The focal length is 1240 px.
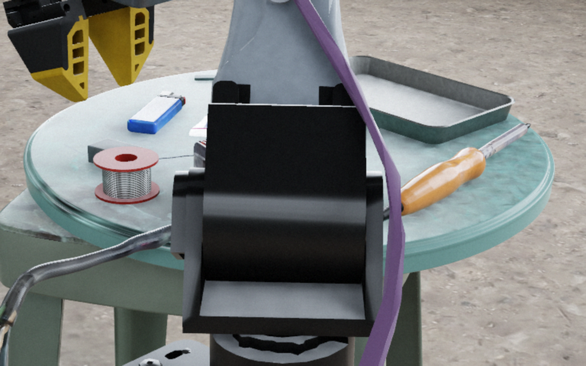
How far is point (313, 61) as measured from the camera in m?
0.531

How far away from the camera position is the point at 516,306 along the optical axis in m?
1.732

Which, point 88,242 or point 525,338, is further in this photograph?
point 525,338

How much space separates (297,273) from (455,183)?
386mm

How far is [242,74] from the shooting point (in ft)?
1.732

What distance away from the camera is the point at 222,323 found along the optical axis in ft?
1.672

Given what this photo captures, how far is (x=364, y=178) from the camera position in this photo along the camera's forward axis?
50.5 cm

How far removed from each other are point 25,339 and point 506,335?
88.5 centimetres

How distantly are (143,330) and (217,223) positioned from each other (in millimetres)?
746

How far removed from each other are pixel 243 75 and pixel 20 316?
1.470 feet

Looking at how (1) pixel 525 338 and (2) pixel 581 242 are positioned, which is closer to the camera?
(1) pixel 525 338

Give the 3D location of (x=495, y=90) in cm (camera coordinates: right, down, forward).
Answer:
(43.2, -19.8, 265.0)

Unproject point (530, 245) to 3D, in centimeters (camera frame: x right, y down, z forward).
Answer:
(36.8, 9.6, 192.3)

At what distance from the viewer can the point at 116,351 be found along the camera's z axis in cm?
120.3

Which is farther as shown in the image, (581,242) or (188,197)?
(581,242)

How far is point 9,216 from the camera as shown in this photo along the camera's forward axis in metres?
0.893

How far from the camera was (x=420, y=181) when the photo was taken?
2.819 ft

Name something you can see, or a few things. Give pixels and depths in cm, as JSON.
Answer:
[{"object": "sleeved wiring harness", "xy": [52, 269], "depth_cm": 76.2}, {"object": "red solder spool", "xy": [117, 184], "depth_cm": 86.9}, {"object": "tin tray", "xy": [400, 97], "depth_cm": 109.6}, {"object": "blue lighter", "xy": [147, 114], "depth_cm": 101.5}, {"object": "orange handled soldering iron", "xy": [449, 177], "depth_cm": 87.8}]
